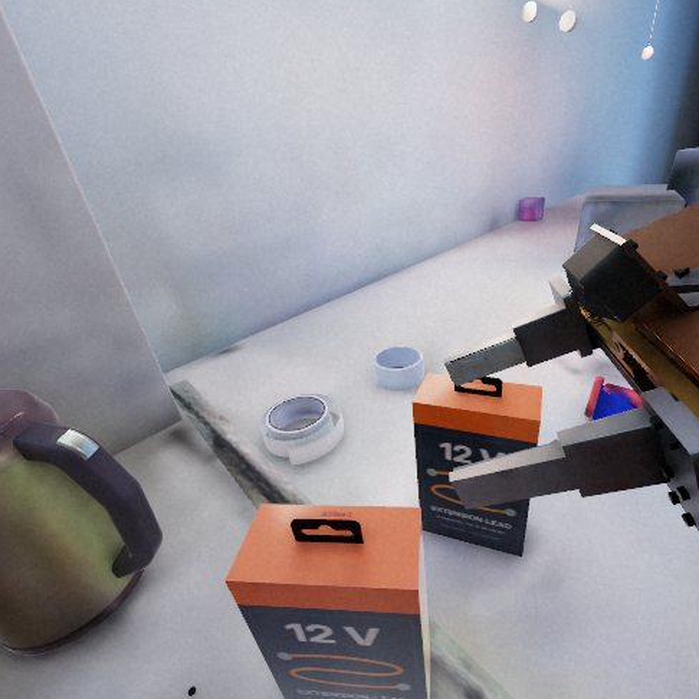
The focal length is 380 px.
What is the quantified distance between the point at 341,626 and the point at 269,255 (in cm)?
86.5

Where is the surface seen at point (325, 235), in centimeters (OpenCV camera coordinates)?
(-5.4, -31.3, 107.2)

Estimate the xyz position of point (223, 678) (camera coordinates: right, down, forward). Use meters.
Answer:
(-0.104, 0.282, 0.334)

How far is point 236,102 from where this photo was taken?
0.835 meters

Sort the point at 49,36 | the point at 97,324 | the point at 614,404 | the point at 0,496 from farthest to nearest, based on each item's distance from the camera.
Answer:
the point at 49,36 > the point at 97,324 > the point at 614,404 > the point at 0,496

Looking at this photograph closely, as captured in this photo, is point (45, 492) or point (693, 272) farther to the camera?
point (45, 492)

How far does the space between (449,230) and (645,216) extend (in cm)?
65.3

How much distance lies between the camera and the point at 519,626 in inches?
12.59

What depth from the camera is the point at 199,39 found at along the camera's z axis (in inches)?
30.09

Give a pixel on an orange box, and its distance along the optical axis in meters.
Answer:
[330, 580], 0.208 meters

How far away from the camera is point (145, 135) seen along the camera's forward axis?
746mm

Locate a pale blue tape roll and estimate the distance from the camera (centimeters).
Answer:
(414, 373), 66.6 centimeters

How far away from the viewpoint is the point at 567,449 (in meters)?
0.112

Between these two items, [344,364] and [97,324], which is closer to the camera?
[97,324]

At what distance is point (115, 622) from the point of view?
39.7cm

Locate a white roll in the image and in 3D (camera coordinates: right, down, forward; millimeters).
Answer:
(278, 414), at (-106, 104, 617)

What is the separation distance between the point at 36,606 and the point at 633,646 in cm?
51.4

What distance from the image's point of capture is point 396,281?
1.232 meters

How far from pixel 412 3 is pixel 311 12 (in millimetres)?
381

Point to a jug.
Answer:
[40,534]

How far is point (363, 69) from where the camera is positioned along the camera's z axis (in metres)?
1.023
